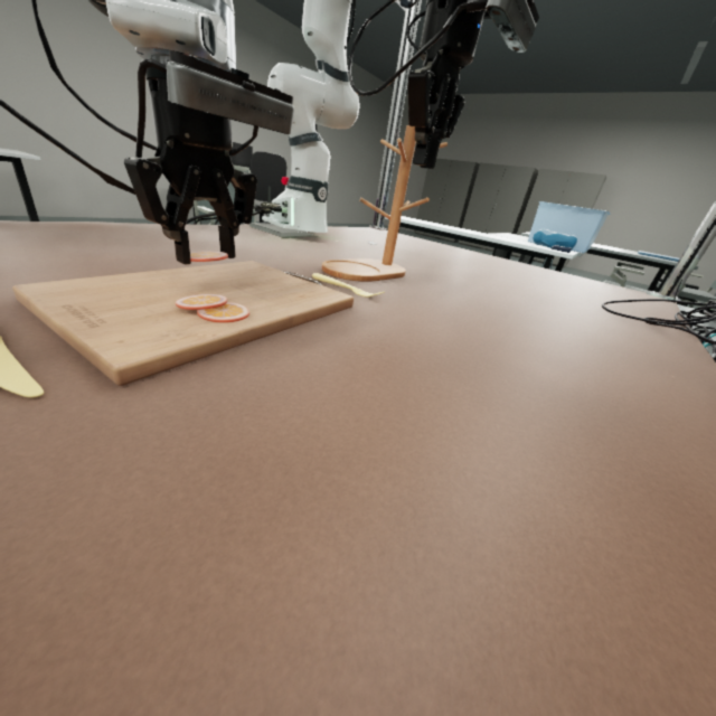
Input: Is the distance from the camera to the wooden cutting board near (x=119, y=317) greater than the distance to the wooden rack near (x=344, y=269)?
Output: no
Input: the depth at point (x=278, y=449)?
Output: approx. 22 cm
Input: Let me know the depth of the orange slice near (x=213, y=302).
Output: approx. 37 cm
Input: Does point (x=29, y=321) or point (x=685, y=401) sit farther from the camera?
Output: point (x=685, y=401)
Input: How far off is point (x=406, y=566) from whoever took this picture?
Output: approx. 17 cm
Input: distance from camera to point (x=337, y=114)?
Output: approx. 87 cm
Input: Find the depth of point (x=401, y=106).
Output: approx. 135 cm
